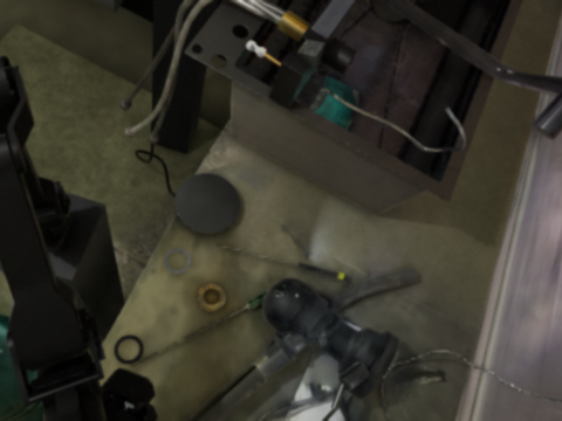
Distance, the brass locking nut at (x=201, y=301) to pixel (x=335, y=20)?
a) 93.1 cm
b) 47.8 cm
b)
Find the distance between the round grey drain cover at (x=205, y=205) and the camera.
a) 90.6 cm
b) 260.2 cm
c) 441.2 cm
d) 153.5 cm
a)
Checking: how far is the brass locking nut at (x=201, y=301) from my camera right now?
a) 366.6 cm
b) 176.3 cm
c) 84.8 cm
d) 762.4 cm
c)
distance camera pixel (x=117, y=54)
a) 213.1 cm
b) 752.4 cm
c) 1413.6 cm
d) 400.4 cm
a)
Which object has the greater depth, pixel (x=19, y=190) or the green handled screwdriver at (x=254, y=302)?
a) the green handled screwdriver at (x=254, y=302)
b) pixel (x=19, y=190)
a)
How far off is pixel (x=335, y=20) from whoever took this picture?
a) 152.4 cm
b) 75.6 cm
b)
In this picture, how far from the camera is pixel (x=180, y=59)?
a) 152.2 cm
b) 273.4 cm
c) 491.1 cm
a)
Camera distance of pixel (x=255, y=139)?
a) 162.5 cm
b) 32.2 cm
c) 94.7 cm
d) 55.2 cm
c)
